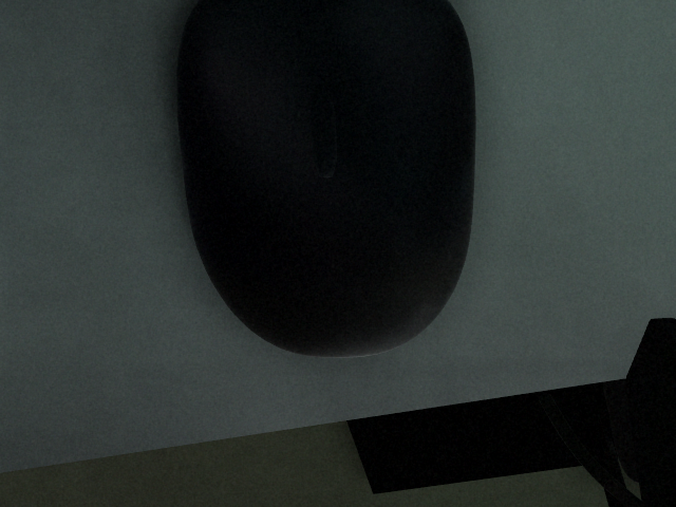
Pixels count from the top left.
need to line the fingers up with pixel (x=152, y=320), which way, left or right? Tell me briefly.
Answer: Left, judging by the image.
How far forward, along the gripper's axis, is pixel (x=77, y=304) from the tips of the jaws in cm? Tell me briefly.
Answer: Something like 9.3 centimeters.
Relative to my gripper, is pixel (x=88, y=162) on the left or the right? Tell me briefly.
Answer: Looks like left.
